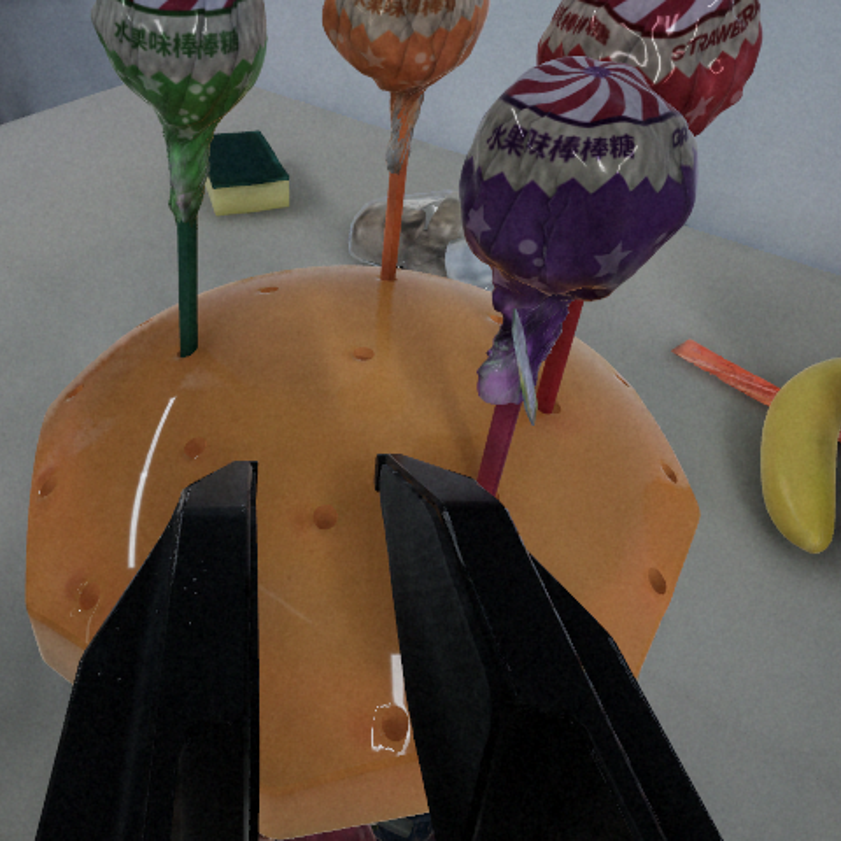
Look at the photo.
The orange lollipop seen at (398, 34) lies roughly 7 centimeters from the fingertips.
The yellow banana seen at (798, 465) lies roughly 38 centimeters from the fingertips.
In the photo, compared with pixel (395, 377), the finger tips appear lower.
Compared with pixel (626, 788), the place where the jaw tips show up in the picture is higher.
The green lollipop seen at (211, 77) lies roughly 6 centimeters from the fingertips.
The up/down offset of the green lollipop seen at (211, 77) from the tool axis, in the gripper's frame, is 5 centimeters up.
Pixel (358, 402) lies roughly 4 centimeters from the fingertips.
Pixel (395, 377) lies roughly 5 centimeters from the fingertips.
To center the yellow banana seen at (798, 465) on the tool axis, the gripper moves 27 centimeters right and 16 centimeters down.
